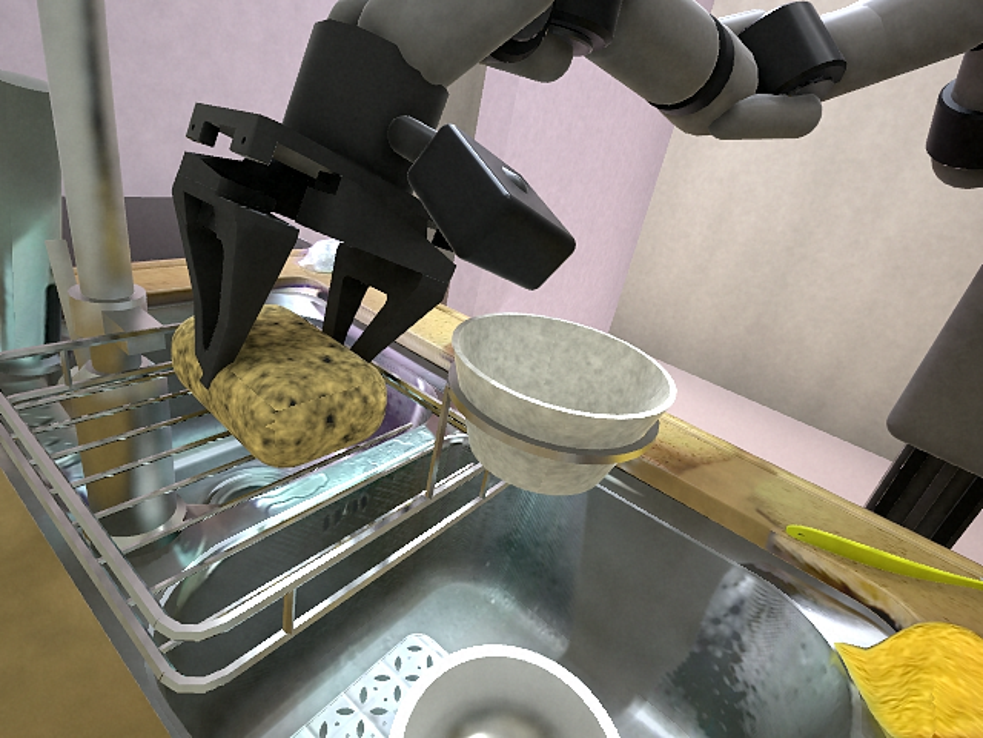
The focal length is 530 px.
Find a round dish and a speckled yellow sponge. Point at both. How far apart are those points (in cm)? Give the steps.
Round dish: pixel (592, 375), depth ≈ 19.6 cm
Speckled yellow sponge: pixel (284, 423), depth ≈ 18.8 cm
Difference in the image plane ≈ 11.3 cm
Depth difference = 19.6 − 18.8 = 0.8 cm
Straight-line distance = √(difference in the image plane² + depth difference²) = √(11.3² + 0.8²) = 11.3 cm
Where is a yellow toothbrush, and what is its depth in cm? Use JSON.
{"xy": [819, 541], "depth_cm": 39.7}
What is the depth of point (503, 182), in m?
0.146
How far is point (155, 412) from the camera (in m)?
0.289
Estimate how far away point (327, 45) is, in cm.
19.0
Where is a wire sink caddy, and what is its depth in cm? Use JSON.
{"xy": [326, 557], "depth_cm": 15.1}
